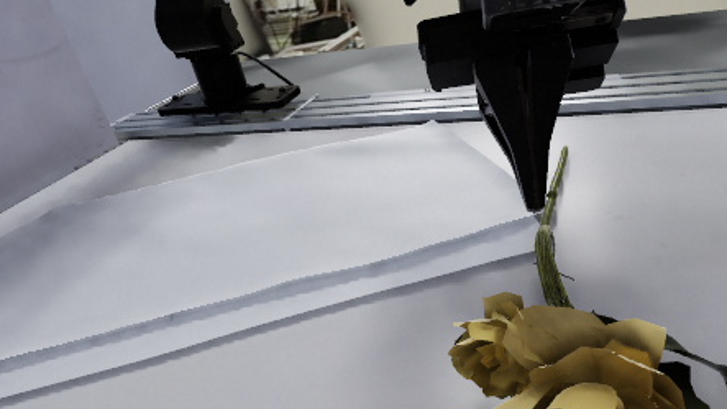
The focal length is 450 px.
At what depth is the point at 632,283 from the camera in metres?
0.253

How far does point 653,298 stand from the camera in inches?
9.48

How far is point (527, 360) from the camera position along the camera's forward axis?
6.21 inches

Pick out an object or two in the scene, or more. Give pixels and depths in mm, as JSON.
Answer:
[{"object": "white wrapping paper", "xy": [238, 263], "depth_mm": 338}]

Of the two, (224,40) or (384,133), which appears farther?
(224,40)

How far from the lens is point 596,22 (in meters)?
0.215

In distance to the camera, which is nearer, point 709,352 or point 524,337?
point 524,337

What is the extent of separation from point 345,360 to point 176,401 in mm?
90

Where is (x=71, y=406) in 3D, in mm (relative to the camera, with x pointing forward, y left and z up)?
(257, 157, -109)

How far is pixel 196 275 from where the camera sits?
33.5 centimetres

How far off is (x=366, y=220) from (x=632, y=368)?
0.769 feet

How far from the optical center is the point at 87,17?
2.261ft

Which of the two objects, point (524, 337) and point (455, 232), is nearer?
point (524, 337)

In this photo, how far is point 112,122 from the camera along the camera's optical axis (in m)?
0.732

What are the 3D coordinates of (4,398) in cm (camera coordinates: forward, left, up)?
(27.3, 20.4, -11.0)

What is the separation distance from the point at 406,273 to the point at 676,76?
41.8 cm

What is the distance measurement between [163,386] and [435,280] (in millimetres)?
167

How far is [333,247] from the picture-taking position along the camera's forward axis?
333 mm
